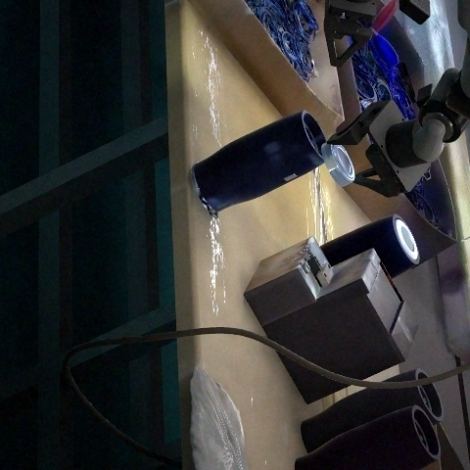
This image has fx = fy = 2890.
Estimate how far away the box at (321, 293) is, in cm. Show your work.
True size ≈ 20.6 cm
Endpoints: (293, 244), (369, 376)
Apparent size = √((369 - 293)² + (376 - 244)²) = 152 px
Depth = focal length × true size / apparent size = 2890 × 20.6 / 152 = 391.7 cm
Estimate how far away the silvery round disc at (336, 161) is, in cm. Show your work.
True size ≈ 5.6 cm
Endpoints: (328, 144), (348, 183)
Apparent size = √((348 - 328)² + (183 - 144)²) = 44 px
Depth = focal length × true size / apparent size = 2890 × 5.6 / 44 = 367.8 cm
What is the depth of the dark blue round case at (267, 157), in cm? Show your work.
True size ≈ 18.2 cm
Endpoints: (196, 193), (323, 130)
Apparent size = √((323 - 196)² + (193 - 130)²) = 142 px
Depth = focal length × true size / apparent size = 2890 × 18.2 / 142 = 370.4 cm
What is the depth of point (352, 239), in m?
3.86
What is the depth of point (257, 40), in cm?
407.4
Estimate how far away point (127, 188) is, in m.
5.17
